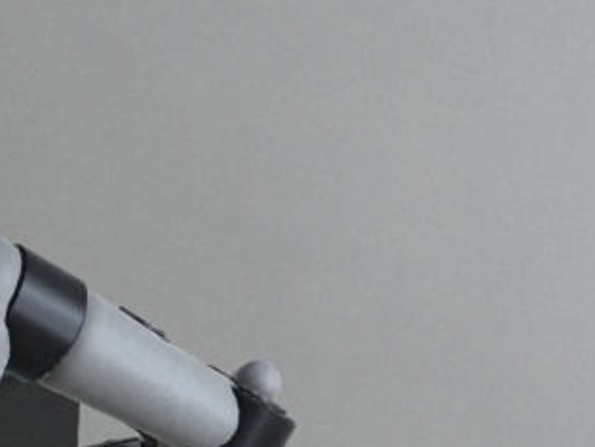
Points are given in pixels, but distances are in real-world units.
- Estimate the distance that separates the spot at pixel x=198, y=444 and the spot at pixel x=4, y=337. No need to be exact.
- about 0.2 metres
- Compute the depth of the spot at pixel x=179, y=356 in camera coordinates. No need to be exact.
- about 2.9 metres
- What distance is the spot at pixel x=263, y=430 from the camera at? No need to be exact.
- about 2.9 metres
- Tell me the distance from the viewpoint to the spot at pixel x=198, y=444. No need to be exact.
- about 2.9 metres
